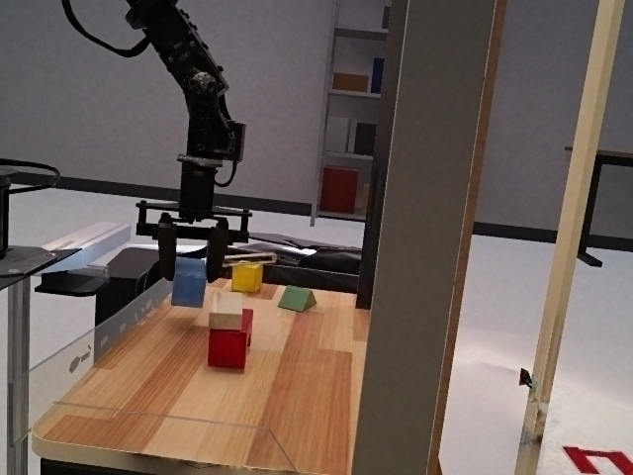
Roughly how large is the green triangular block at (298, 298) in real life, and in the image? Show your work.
Actual size: about 4.0 cm
Endpoints: (282, 295), (317, 303)
Size in pixels = sqrt((317 - 282)^2 + (303 - 295)^2) = 36 px
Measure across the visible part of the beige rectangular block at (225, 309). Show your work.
Actual size: about 2.5 cm
Endpoints: (209, 309), (242, 311)
Size in pixels = sqrt((242 - 209)^2 + (311 - 309)^2) = 33 px
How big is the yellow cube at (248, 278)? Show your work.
Actual size: about 3.6 cm
Endpoints: (231, 278), (262, 278)
Size in pixels = 262 - 231 = 31 px
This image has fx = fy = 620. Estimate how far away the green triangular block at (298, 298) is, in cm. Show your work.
Depth = focal length * actual size / size in pixels = 620 * 4.0 / 36 = 68.9 cm
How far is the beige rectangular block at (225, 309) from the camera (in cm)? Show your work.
Depth = focal length * actual size / size in pixels = 620 * 2.5 / 33 = 47.0 cm
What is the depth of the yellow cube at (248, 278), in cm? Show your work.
Depth = focal length * actual size / size in pixels = 620 * 3.6 / 31 = 72.0 cm
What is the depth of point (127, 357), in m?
0.485
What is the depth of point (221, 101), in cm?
55.0
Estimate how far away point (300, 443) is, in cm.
38.3
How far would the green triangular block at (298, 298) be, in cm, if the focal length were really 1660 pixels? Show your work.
Depth = focal length * actual size / size in pixels = 1660 * 4.0 / 36 = 184.4 cm
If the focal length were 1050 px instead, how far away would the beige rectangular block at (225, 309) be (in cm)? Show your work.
Depth = focal length * actual size / size in pixels = 1050 * 2.5 / 33 = 79.5 cm
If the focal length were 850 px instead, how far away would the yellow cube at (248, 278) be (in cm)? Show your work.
Depth = focal length * actual size / size in pixels = 850 * 3.6 / 31 = 98.7 cm
